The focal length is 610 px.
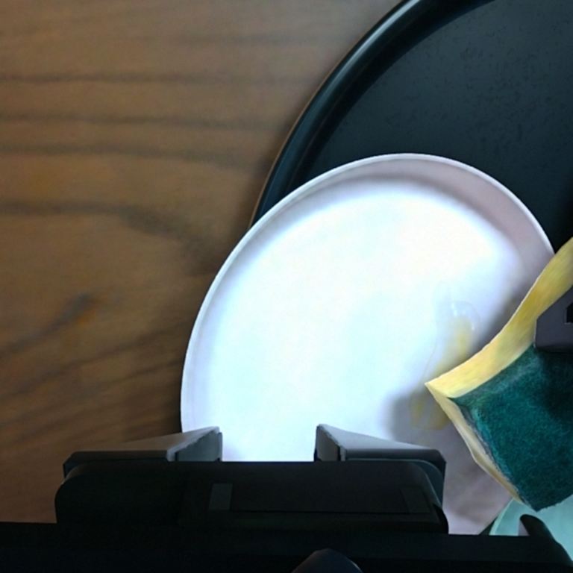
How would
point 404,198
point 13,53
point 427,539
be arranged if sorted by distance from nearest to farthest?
point 427,539 → point 13,53 → point 404,198

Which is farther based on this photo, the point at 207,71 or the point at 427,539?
the point at 207,71

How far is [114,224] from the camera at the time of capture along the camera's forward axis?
0.252 metres

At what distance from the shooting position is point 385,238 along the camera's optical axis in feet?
0.855

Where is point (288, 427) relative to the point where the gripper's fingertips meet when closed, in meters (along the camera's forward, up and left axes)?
(0.062, -0.008, -0.006)

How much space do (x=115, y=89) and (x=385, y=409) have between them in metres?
0.178

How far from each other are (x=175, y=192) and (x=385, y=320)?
105 millimetres

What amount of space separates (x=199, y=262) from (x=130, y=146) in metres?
0.055

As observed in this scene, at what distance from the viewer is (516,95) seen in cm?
27.7

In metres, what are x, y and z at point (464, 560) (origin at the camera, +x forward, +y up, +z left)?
(0.091, -0.041, -0.027)

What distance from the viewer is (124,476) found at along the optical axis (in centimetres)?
11.3

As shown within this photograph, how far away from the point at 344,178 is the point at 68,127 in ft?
0.364

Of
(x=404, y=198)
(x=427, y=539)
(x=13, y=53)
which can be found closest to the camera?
(x=427, y=539)

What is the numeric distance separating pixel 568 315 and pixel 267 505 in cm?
17.1

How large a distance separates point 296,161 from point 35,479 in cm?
17.6

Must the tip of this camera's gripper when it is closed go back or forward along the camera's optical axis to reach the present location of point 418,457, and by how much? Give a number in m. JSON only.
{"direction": "back", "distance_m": 0.076}

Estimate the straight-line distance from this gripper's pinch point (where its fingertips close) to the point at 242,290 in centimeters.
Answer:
6.7

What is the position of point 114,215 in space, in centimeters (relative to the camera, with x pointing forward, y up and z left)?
(25.1, 2.9, 7.1)

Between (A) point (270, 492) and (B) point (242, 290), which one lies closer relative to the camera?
(A) point (270, 492)

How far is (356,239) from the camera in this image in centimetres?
25.5

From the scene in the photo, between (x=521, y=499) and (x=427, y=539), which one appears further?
(x=521, y=499)

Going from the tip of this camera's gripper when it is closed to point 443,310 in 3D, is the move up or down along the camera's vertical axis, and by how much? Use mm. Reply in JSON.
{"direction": "up", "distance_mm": 40}

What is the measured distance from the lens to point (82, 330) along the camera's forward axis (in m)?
0.257

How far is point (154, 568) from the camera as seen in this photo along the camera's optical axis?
92mm

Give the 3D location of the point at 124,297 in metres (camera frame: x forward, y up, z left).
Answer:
(0.259, -0.005, 0.068)

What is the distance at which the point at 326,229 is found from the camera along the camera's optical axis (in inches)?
9.83

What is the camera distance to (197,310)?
0.267 metres
